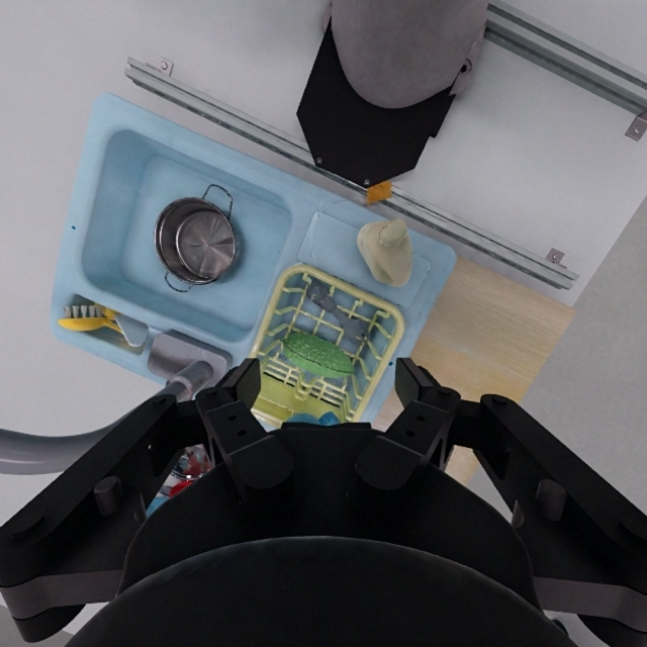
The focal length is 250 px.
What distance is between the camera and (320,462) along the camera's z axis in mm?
69

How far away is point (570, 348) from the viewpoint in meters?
1.071

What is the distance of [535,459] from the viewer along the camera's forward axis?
2.70 inches

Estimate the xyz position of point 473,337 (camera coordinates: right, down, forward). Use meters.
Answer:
(0.209, 0.019, 0.347)

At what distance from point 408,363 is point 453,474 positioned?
0.370 metres

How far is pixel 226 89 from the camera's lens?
1.047 ft

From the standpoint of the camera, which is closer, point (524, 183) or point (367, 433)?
point (367, 433)

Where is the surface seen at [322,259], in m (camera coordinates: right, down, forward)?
(-0.001, -0.066, 0.254)

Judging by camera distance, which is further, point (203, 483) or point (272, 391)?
point (272, 391)

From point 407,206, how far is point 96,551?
1.182 ft

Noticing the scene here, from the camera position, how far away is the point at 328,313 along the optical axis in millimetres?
328

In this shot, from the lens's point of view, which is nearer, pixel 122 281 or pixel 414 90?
pixel 414 90

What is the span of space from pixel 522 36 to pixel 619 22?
11.8cm

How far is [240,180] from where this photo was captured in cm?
25.7

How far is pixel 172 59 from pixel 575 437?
1.805 m

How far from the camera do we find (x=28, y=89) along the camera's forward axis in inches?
13.17

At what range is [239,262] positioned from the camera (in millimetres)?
323
